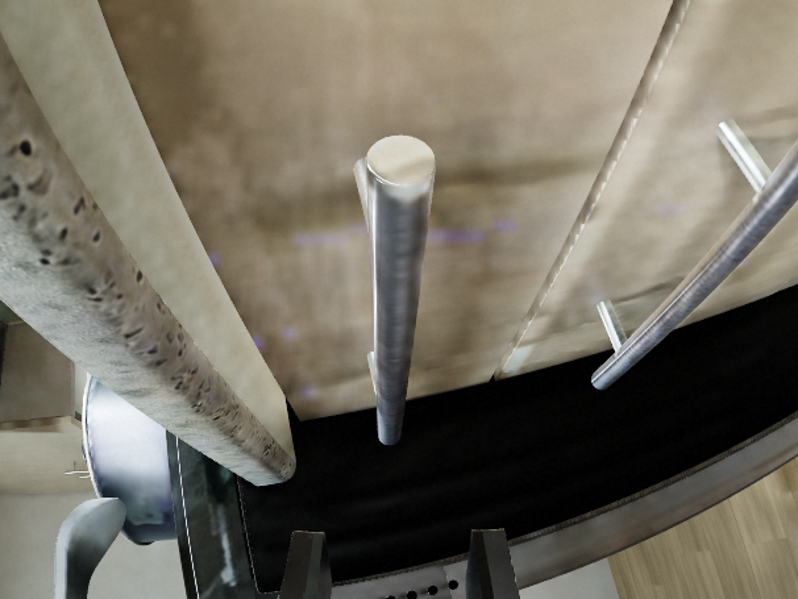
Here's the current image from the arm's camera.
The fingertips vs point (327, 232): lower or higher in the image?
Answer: lower
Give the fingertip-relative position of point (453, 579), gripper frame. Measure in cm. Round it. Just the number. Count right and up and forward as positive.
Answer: [3, -16, 12]
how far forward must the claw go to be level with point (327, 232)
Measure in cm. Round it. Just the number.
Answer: 7
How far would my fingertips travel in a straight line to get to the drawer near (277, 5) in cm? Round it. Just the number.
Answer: 12
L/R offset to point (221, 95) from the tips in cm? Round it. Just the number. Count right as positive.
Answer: -4
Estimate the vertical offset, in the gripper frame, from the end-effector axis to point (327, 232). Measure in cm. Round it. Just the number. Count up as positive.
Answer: 6
